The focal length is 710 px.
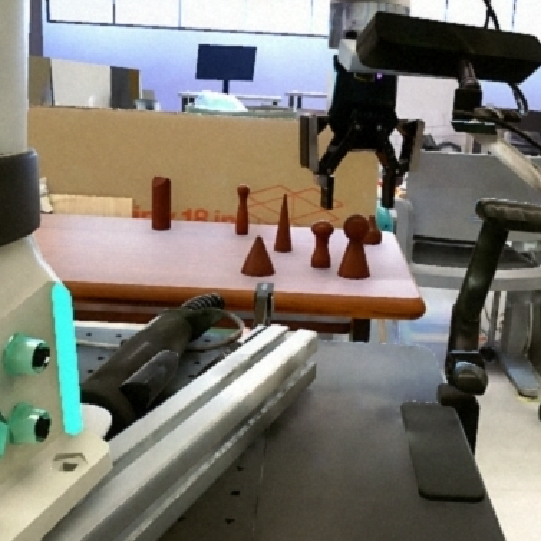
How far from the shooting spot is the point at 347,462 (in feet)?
1.500

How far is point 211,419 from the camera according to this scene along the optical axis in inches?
15.72

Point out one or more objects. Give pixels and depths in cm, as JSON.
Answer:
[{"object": "dark red short cone", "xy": [263, 261], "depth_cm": 81.1}, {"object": "dark red tall cylinder", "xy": [162, 197], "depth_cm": 100.5}, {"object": "dark red large pawn", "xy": [355, 224], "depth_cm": 79.7}]

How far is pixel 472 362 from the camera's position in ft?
1.725

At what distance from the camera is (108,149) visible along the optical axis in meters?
1.114

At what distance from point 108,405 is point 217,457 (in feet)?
0.238

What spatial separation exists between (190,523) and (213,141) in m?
0.799

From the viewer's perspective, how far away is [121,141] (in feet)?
3.648

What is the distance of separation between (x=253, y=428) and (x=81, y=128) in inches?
31.12

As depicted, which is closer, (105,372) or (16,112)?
(16,112)

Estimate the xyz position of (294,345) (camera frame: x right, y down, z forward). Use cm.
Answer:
(1.8, 5.3, 51.1)

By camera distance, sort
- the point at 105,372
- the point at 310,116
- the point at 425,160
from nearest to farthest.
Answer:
the point at 105,372 → the point at 310,116 → the point at 425,160

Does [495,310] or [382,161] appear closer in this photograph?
[382,161]

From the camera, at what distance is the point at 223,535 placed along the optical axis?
1.200ft

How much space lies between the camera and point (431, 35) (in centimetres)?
52.6

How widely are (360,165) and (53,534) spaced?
85.9cm

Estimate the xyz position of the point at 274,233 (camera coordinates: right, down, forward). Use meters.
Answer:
(0.007, -0.055, 1.031)

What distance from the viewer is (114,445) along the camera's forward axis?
1.214ft
